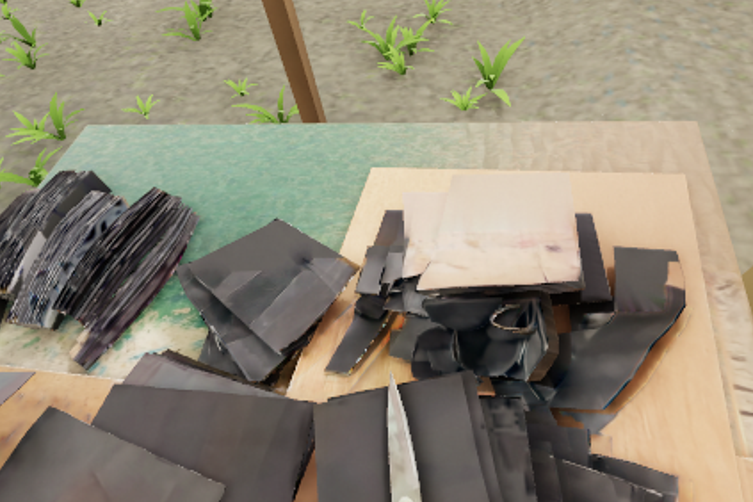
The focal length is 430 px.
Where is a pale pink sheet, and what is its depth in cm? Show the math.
Pixel: (510, 218)
Endpoints: (404, 234), (576, 225)
Span in pixels = √((576 − 404)² + (234 − 225)²) = 172 px
Real span ≈ 16.2 cm
Depth = focal length × real span / span in pixels = 430 × 16.2 / 172 = 40.5 cm
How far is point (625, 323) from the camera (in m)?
0.463
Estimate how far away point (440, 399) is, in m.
0.372
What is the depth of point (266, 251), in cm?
54.8
